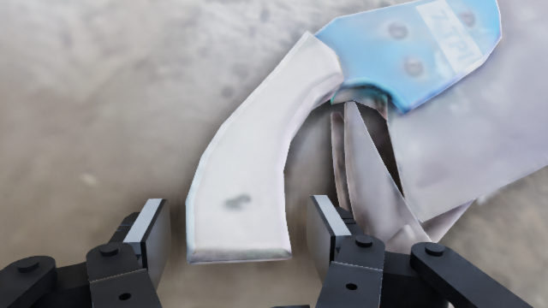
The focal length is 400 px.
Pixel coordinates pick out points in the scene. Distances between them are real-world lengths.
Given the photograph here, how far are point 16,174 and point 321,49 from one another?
0.13 m

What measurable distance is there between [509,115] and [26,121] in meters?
0.20

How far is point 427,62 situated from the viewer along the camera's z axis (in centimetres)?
17.0

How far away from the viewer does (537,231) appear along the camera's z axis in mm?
188

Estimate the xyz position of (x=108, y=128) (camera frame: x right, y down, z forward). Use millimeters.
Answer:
(-68, -10, 164)

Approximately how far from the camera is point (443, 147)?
0.16 m

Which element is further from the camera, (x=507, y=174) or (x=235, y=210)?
(x=507, y=174)

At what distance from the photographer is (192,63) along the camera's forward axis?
0.567 feet

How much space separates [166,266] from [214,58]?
9.1 cm

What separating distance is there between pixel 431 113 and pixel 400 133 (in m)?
0.02

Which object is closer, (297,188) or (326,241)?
(326,241)

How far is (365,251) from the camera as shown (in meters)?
0.11

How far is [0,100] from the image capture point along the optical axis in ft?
0.52

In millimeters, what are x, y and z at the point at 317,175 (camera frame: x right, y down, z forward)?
(19, 10, 175)

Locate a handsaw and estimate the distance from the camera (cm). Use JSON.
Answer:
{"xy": [457, 145], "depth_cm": 16.2}

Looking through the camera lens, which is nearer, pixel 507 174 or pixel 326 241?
pixel 326 241

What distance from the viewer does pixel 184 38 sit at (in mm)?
175

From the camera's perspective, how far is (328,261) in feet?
0.41
